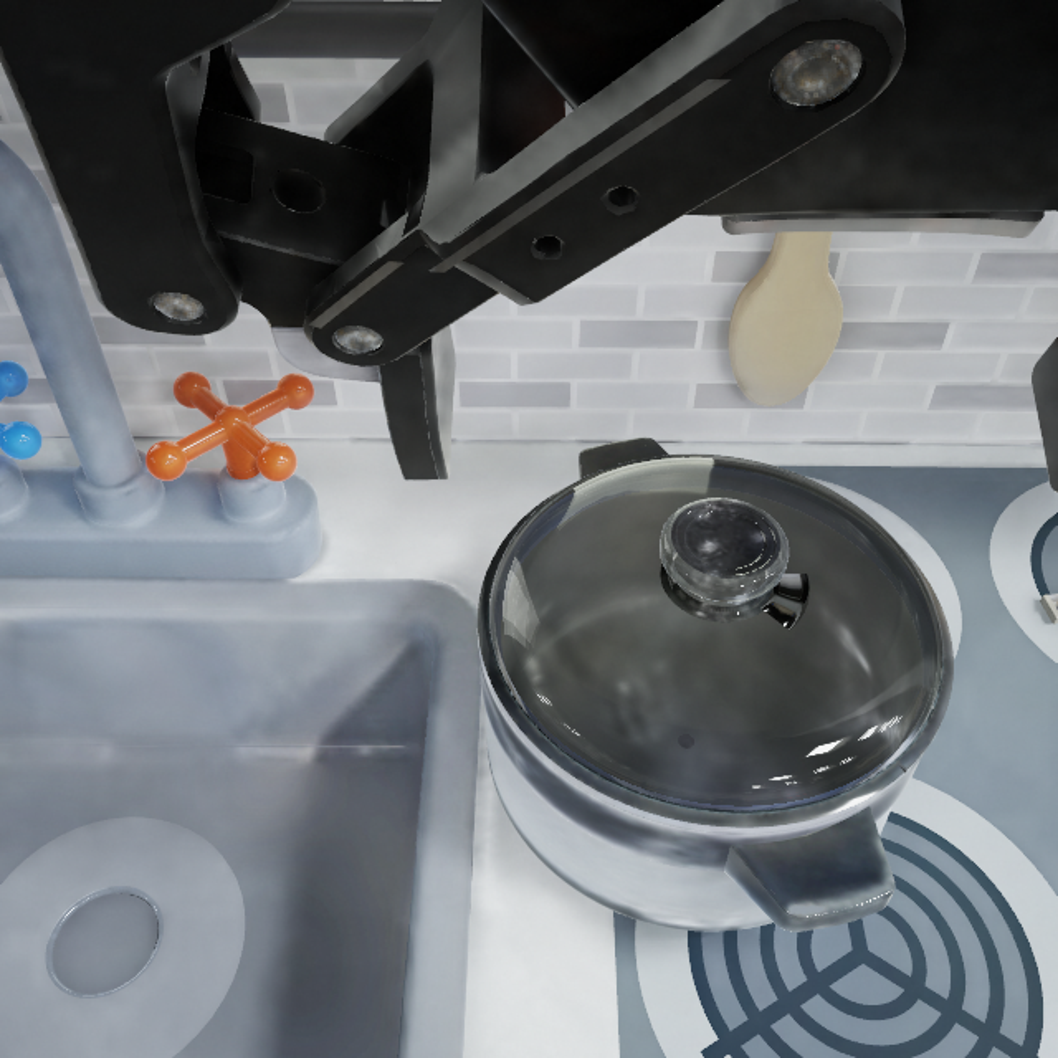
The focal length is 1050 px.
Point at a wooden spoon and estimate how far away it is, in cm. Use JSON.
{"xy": [804, 333], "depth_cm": 37.0}
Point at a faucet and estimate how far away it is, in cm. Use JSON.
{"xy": [100, 435], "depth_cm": 33.1}
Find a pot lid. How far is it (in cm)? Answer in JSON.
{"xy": [731, 595], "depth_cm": 24.6}
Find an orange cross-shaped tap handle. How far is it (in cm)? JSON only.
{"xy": [248, 463], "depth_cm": 34.4}
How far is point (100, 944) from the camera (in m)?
0.347
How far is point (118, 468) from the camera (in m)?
0.342
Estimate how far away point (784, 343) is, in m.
0.373
